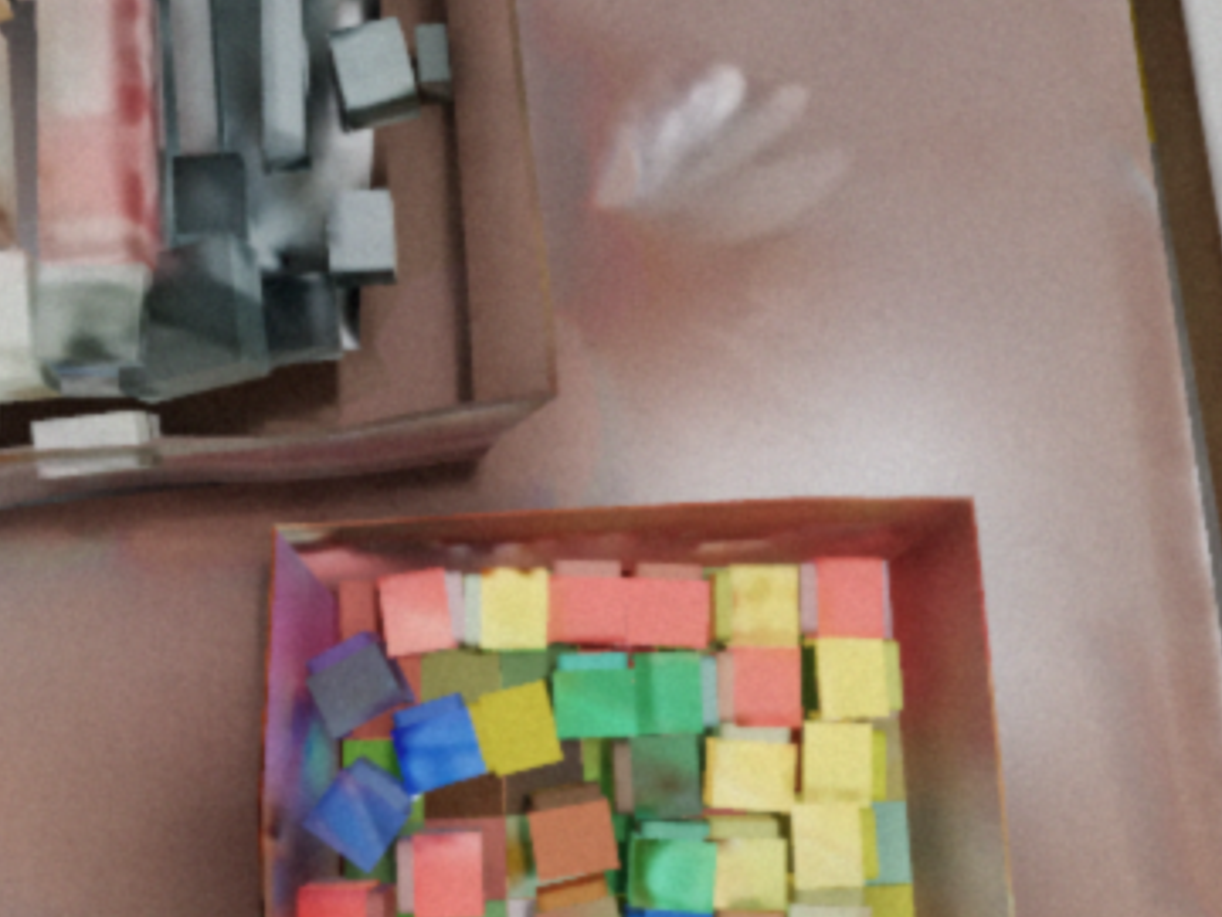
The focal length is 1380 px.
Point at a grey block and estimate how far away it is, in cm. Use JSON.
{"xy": [364, 62], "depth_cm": 25.3}
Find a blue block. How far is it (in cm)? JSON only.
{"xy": [446, 721], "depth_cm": 25.6}
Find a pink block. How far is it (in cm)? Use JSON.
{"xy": [96, 28], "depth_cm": 24.2}
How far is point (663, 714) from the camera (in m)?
0.26
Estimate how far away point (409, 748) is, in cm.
25.6
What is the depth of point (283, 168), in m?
0.26
